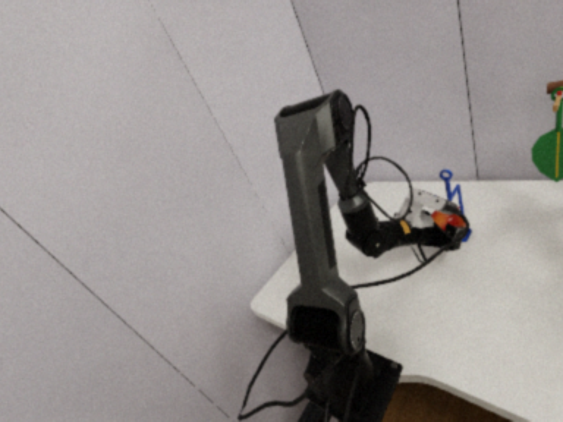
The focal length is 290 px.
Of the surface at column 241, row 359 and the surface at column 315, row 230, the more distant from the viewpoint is the surface at column 241, row 359.
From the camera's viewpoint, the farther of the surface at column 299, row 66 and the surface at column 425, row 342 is the surface at column 299, row 66.
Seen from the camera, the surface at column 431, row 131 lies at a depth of 78.3cm.
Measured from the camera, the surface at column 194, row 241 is 68.2cm away.
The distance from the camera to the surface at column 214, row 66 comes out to 68.5cm.
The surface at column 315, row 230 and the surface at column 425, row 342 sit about 32.3cm from each other.
